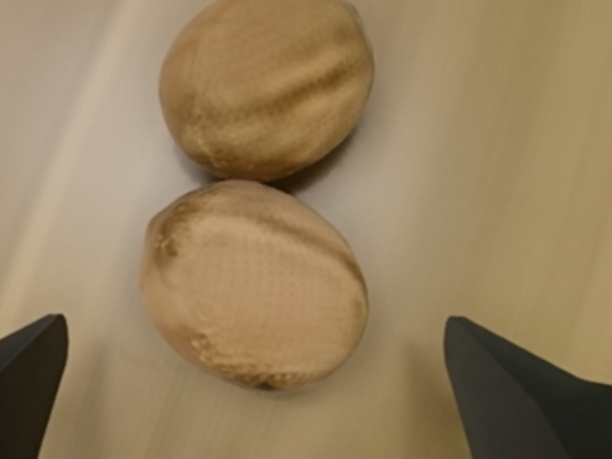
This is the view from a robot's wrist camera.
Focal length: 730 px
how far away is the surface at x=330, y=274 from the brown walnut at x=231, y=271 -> 1.4cm.
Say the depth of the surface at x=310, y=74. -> 10.2cm.
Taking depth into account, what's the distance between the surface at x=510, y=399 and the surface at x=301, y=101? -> 5.3cm.
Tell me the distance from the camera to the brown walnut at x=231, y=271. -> 9.9cm.
